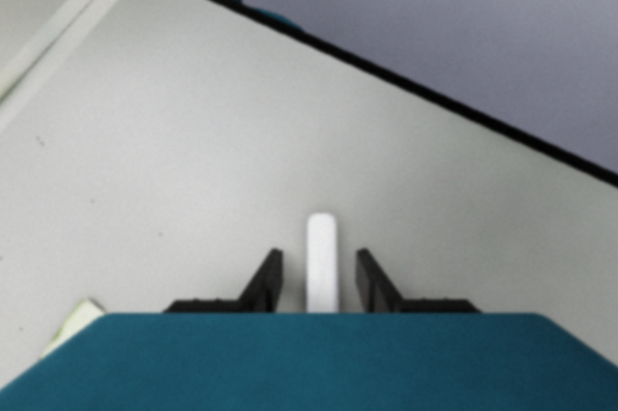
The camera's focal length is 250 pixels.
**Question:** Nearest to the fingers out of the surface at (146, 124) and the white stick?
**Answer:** the white stick

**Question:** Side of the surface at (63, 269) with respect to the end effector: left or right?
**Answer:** left

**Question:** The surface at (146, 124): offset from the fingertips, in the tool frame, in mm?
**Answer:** left by 136 millimetres, up by 93 millimetres, forward by 58 millimetres

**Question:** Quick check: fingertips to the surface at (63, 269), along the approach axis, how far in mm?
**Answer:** 13 millimetres

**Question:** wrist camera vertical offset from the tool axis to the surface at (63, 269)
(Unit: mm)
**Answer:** down by 9 millimetres

